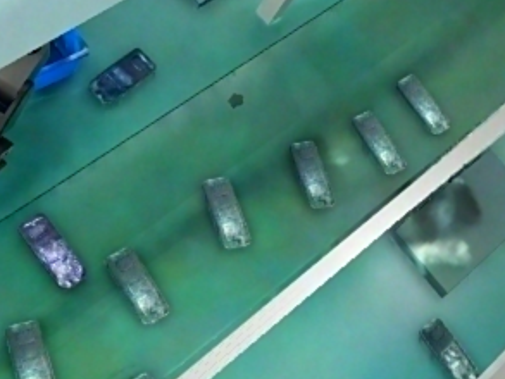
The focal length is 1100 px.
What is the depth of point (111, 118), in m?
1.677
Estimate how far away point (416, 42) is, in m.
1.971
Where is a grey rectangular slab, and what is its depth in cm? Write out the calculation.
Pixel: (448, 250)
Edge pixels: (439, 192), (491, 252)
Apparent span = √((491 - 439)² + (252 - 192)²) = 79 px
Actual span ≈ 13.2 cm
Distance from the camera = focal length × actual span / apparent span = 1100 × 13.2 / 79 = 183.8 cm
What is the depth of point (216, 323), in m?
1.616
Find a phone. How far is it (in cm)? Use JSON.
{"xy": [467, 371], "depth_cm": 173.5}
